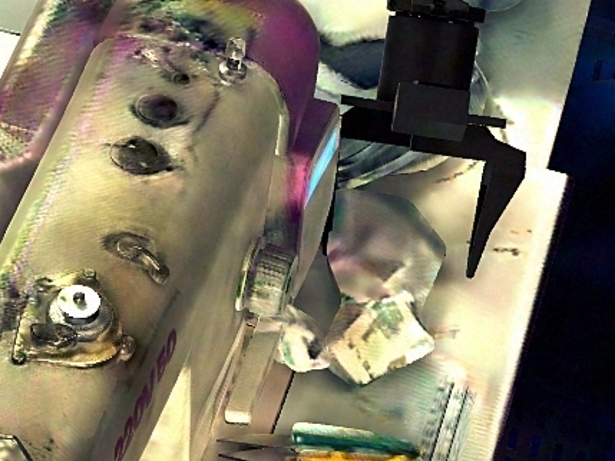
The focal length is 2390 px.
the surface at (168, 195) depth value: 4.0ft
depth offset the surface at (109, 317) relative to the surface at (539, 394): -1.7ft
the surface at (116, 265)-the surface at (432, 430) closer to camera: The surface at (116, 265)
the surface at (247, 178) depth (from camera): 4.2ft
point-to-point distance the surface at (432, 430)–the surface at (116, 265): 1.0ft
